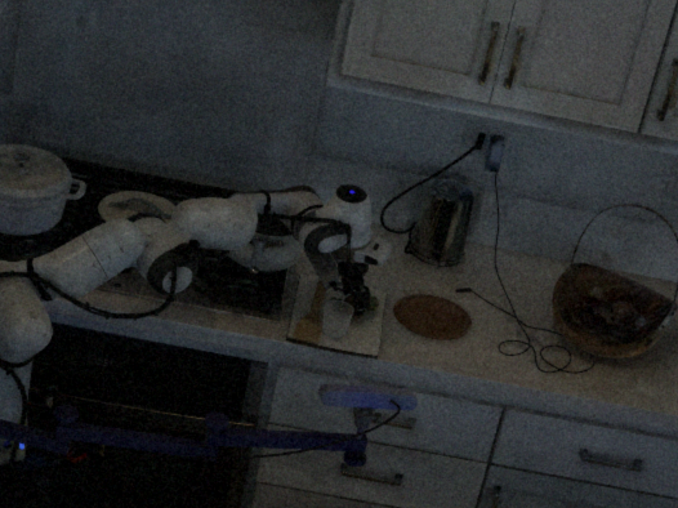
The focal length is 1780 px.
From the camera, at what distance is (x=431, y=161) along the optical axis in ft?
14.890

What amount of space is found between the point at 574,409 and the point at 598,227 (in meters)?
0.649

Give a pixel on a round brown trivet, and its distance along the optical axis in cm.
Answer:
(428, 310), 428.7 cm

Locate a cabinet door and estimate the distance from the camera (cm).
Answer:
(454, 29), 401.7 cm

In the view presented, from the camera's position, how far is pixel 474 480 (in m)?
4.242

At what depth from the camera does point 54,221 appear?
4.173 meters

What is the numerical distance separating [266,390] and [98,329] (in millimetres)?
414

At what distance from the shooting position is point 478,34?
4020 mm

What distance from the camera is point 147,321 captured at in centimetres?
405.1

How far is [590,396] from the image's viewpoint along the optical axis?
13.459ft

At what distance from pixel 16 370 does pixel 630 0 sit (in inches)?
61.77

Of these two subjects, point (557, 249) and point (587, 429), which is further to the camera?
point (557, 249)

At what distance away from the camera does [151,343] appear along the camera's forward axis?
161.94 inches

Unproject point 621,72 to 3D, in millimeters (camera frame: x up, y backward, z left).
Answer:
(413, -4045, -646)

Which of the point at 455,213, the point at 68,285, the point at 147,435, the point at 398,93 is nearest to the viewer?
the point at 147,435

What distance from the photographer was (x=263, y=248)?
4095 mm

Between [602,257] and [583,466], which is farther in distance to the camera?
[602,257]

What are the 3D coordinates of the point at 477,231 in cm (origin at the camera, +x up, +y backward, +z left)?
(5.8, -460.6, -35.9)

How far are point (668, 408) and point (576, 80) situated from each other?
2.585 feet

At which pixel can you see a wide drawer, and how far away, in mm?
[646,462], 4186 mm
